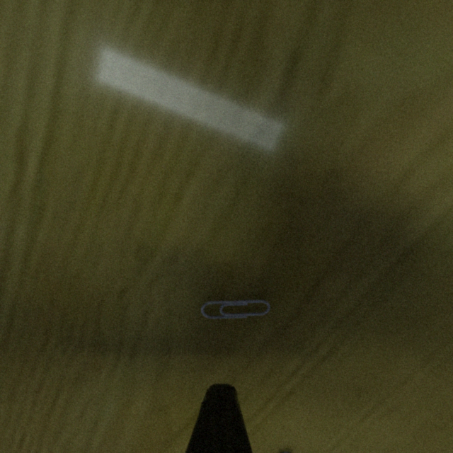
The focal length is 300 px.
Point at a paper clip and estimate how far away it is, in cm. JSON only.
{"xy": [239, 301], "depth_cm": 12.1}
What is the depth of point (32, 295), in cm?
12.2
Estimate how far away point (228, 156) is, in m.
0.099
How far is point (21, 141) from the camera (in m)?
0.096
